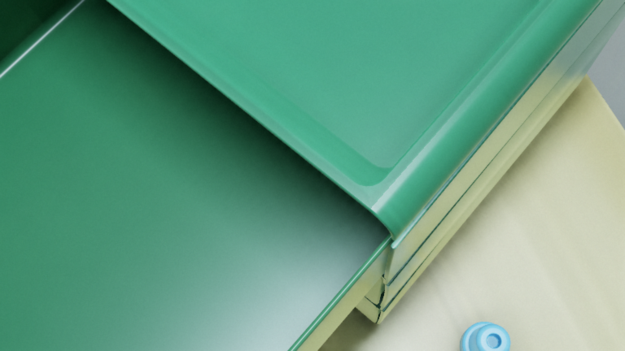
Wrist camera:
distance camera the surface at 467,113
In mm, please.
191

What distance is the surface at 440,228 from the camera at? In mm, please.
283

Can you tell how far the surface at 274,186 is from the camera? In mm, please.
265

I'm trying to figure out if the surface at 91,90 or the surface at 374,197 is closer to the camera. Which?
surface at 374,197

Guess how far the surface at 610,301 is from the lens. In mm, please.
396

